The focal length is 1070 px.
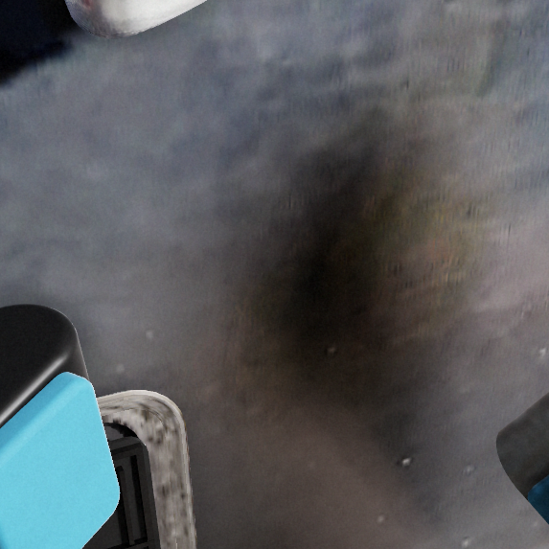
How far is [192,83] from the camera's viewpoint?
5.05 inches

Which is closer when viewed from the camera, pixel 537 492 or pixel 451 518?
pixel 537 492

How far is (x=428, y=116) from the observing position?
0.144m

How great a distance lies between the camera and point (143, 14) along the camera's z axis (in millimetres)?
106

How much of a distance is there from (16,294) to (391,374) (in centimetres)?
5.9

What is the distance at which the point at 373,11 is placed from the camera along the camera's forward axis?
134 millimetres

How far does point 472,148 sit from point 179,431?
56 millimetres

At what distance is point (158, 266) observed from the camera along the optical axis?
0.448ft

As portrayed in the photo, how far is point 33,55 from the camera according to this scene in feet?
0.390

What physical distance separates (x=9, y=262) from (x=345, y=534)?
75 mm

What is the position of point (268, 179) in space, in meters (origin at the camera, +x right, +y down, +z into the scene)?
(-0.001, -0.012, 0.138)

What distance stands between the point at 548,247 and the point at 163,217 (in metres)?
0.062

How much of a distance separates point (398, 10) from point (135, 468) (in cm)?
6.9

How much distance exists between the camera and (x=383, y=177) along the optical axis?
14.5cm

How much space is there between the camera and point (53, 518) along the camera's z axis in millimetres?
115

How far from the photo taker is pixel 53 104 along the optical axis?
4.81 inches

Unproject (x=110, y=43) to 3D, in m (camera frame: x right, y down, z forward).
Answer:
(-0.019, -0.026, 0.122)

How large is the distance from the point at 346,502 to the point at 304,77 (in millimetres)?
70

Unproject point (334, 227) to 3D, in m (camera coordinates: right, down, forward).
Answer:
(0.008, -0.006, 0.145)
